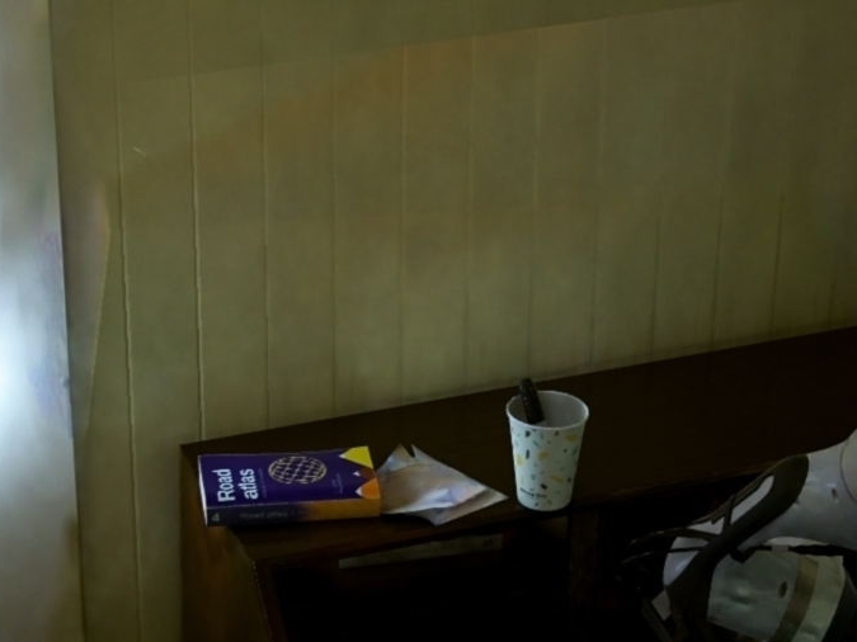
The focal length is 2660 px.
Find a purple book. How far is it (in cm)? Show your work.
Pixel: (297, 475)
Edge pixels: (200, 491), (376, 481)
Apparent size = sqrt((376 - 200)^2 + (491 - 481)^2) = 176 px
Actual size: about 19.4 cm
Distance = focal length * actual size / apparent size = 2660 * 19.4 / 176 = 293.2 cm
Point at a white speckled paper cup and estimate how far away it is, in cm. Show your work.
Pixel: (552, 463)
Edge pixels: (547, 390), (547, 511)
Apparent size = 511 - 390 = 121 px
Actual size: about 13.3 cm
Distance = focal length * actual size / apparent size = 2660 * 13.3 / 121 = 292.4 cm
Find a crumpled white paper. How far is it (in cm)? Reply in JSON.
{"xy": [405, 472], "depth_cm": 299.2}
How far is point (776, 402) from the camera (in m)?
3.162
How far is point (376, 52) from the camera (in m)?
2.953
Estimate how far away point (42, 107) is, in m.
2.821
